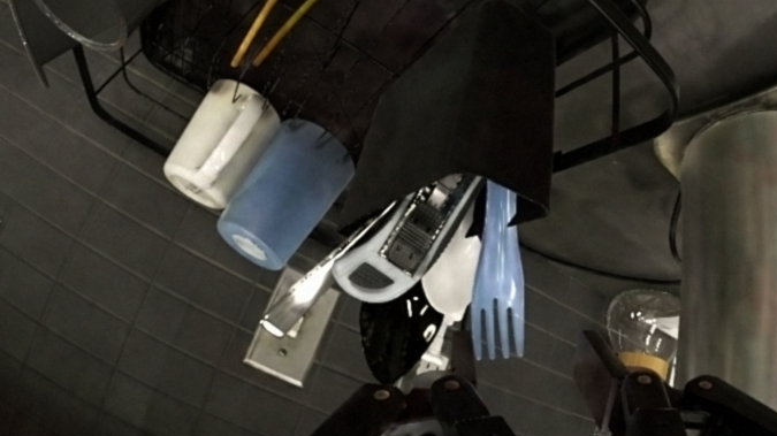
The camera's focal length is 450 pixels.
(1) what's the side-to-side gap from the fingers to the blue cup at 302,182
(Unit: cm)
Solution: Left 15.1 cm.
(2) For alignment with the cutlery holder at 466,107, how should the TCP move sideways and vertically in the tool frame in cm?
Solution: Left 2.0 cm, up 9.2 cm.
(3) How far into the scene is the blue plastic fork at 508,276, counting from the camera in cm?
Solution: About 22.8 cm.
(4) Determine which is closer to the fingertips between point 385,320 and the white cup at 226,138.
Solution: Point 385,320.
(5) distance left right from fingers to point 312,406 in cm?
Solution: Left 16.8 cm.
(6) What is the projected distance from the fingertips to the cutlery holder at 466,107 along the approach direction in cm?
Solution: About 4.1 cm.
(7) Am I supposed to move up or down in my camera frame to point at the blue cup at 302,182?
Solution: Up.
